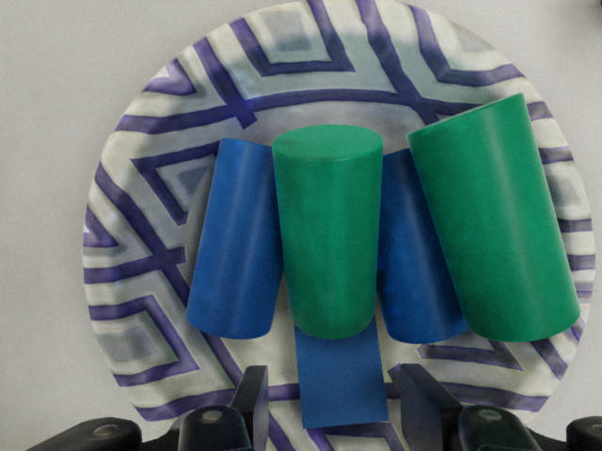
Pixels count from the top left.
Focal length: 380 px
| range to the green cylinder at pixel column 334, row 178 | 9.0 cm |
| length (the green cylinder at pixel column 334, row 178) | 6.4 cm |
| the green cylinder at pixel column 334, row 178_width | 2.8 cm |
